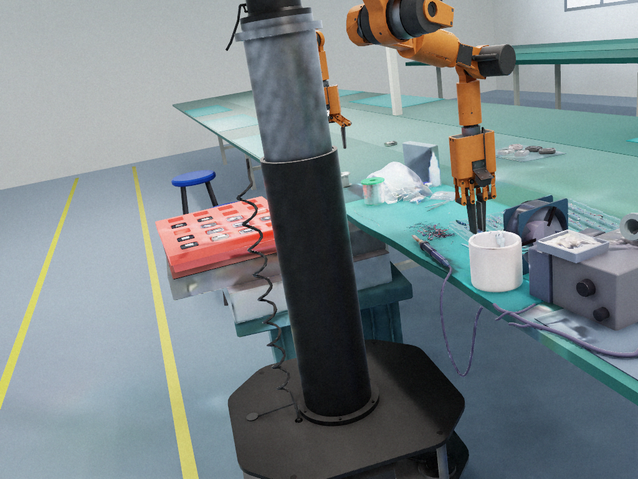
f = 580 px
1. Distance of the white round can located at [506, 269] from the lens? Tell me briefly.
About 96.4 centimetres from the camera.
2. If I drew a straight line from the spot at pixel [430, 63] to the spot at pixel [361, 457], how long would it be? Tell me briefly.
75.8 centimetres or so.
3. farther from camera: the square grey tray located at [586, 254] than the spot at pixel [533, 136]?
no
